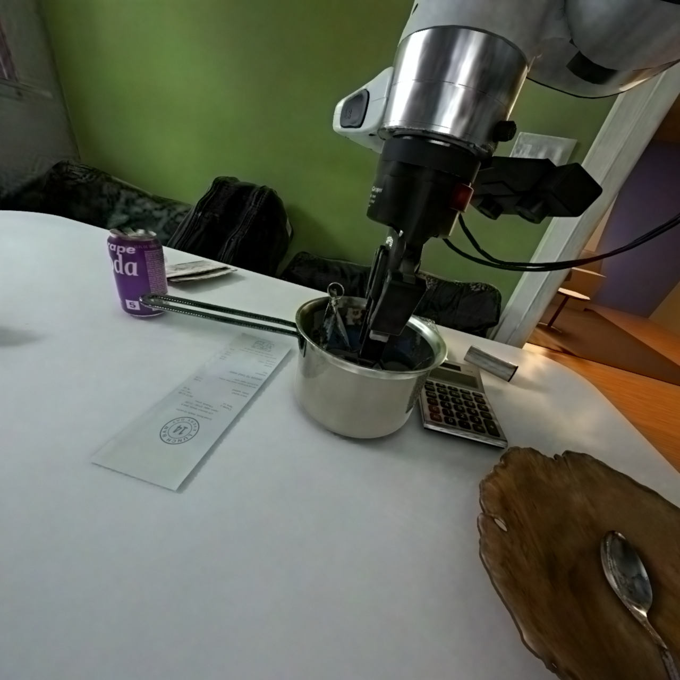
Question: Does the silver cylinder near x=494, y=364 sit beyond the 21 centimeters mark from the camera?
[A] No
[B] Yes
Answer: [B] Yes

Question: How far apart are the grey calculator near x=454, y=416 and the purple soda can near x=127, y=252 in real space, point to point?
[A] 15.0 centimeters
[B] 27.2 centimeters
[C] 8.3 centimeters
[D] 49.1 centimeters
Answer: [D] 49.1 centimeters

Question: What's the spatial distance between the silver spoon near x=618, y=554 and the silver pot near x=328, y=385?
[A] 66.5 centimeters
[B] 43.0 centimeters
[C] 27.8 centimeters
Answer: [C] 27.8 centimeters

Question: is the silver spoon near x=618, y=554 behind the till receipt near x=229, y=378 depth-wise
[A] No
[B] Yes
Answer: [A] No

